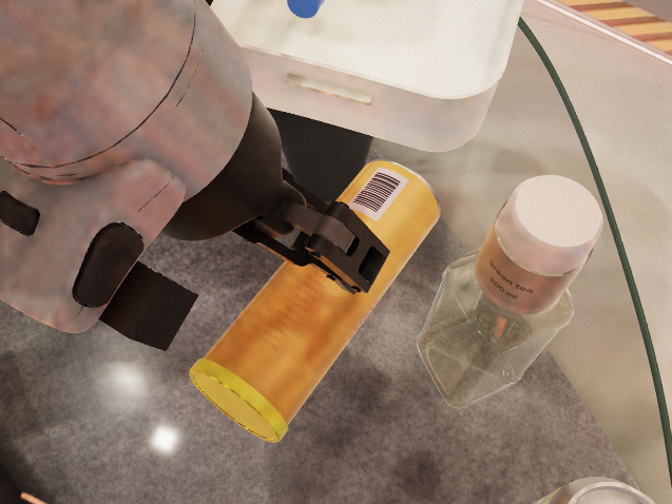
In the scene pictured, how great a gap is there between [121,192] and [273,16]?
1.528ft

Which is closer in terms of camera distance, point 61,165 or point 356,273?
point 61,165

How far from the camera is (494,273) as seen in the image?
339 mm

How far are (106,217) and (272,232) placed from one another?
0.350ft

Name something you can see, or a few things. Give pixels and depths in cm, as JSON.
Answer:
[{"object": "clear bottle", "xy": [472, 307], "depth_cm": 36.8}]

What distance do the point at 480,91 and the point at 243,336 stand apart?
0.833 feet

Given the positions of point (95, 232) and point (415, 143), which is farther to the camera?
point (415, 143)

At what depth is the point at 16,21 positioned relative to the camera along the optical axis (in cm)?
16.3

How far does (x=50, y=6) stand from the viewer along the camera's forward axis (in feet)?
0.546

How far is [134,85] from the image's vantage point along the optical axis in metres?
0.202

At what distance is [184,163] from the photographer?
235 millimetres

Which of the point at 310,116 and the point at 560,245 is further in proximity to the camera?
the point at 310,116

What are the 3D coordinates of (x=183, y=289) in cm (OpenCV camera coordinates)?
(-5.8, 1.4, 25.8)

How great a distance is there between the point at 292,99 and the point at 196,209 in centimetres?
31.1

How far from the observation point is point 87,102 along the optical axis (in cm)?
19.7

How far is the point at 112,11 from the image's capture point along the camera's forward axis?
7.31 inches

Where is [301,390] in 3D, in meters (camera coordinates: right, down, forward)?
(-0.021, 0.084, 0.416)

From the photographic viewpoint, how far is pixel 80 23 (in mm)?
177
